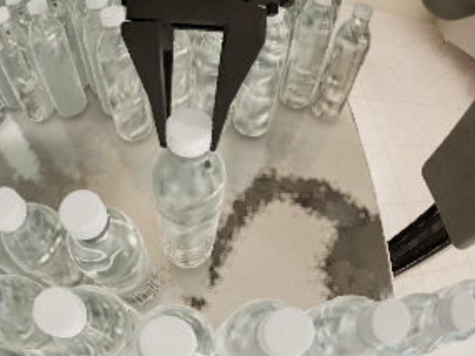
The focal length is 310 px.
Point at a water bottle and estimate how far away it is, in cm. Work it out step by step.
Position in the image: (190, 228)
Opposite edges: (153, 204), (219, 209)
Apparent span = √((219 − 153)² + (209 − 204)²) = 66 px
True span ≈ 4.9 cm
Depth = focal length × true span ÷ apparent span = 310 × 4.9 ÷ 66 = 23.0 cm
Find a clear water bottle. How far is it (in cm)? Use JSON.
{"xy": [120, 255], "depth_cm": 19.4}
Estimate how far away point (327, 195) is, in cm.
41.6
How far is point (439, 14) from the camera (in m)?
0.29
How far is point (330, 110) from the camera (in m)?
0.48
